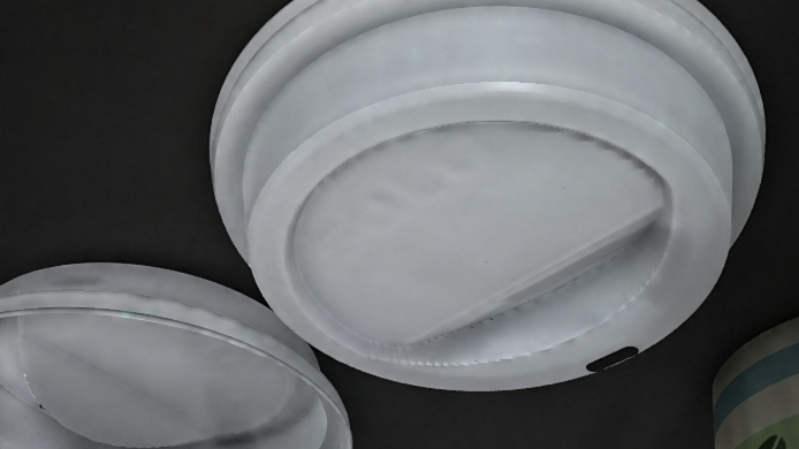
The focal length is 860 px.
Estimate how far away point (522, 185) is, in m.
0.12
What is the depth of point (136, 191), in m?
0.15
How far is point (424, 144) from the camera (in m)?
0.12
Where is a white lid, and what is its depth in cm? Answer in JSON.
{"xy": [400, 217], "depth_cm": 13.0}
